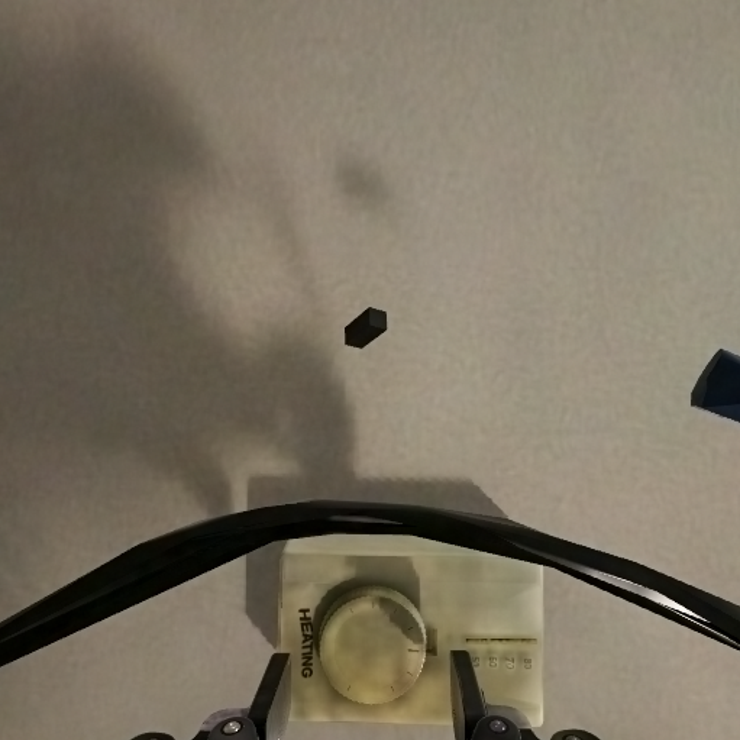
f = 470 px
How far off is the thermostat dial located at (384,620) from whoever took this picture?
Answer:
19 centimetres
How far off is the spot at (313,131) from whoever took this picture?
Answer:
25 centimetres
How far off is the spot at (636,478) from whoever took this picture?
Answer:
23 centimetres
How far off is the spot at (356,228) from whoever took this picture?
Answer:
25 centimetres
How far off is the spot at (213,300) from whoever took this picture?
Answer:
25 centimetres
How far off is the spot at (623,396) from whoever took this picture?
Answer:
24 centimetres
